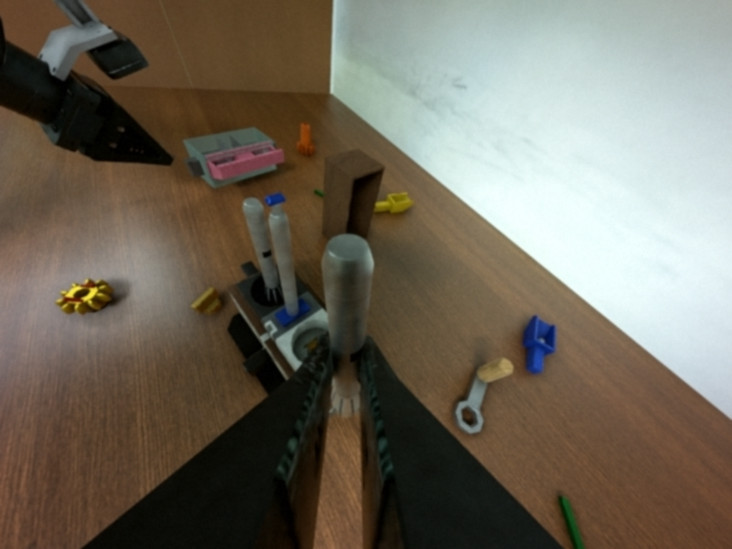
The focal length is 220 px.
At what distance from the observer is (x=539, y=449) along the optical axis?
0.775ft

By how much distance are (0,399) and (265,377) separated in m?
0.20

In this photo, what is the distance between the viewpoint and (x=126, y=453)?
0.18m

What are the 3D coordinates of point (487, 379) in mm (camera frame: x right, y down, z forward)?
(137, 119, 252)

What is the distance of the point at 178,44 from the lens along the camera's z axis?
1.807 feet

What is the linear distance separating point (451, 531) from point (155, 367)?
294mm

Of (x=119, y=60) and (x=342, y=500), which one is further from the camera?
(x=119, y=60)

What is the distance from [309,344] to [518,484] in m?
0.24

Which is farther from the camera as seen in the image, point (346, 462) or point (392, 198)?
point (392, 198)

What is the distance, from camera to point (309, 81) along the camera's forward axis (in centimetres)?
74.1

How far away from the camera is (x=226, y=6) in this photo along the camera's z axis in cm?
54.8

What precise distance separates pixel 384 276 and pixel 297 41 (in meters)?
0.79

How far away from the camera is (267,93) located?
27.28 inches

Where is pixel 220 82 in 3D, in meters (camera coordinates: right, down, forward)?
(-0.413, -0.545, 0.636)

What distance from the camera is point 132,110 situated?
491 millimetres

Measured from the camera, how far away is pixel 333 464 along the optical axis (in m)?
0.20

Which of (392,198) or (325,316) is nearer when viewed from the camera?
(325,316)

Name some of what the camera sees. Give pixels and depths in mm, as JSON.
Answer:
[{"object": "grey rod", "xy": [348, 257], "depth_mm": 45}, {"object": "pink open-top container", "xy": [209, 164], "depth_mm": 353}, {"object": "post", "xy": [284, 258], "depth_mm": 138}, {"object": "yellow scoop", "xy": [400, 200], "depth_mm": 454}, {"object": "cover", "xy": [348, 199], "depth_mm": 278}, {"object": "yellow knob", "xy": [206, 307], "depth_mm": 250}]
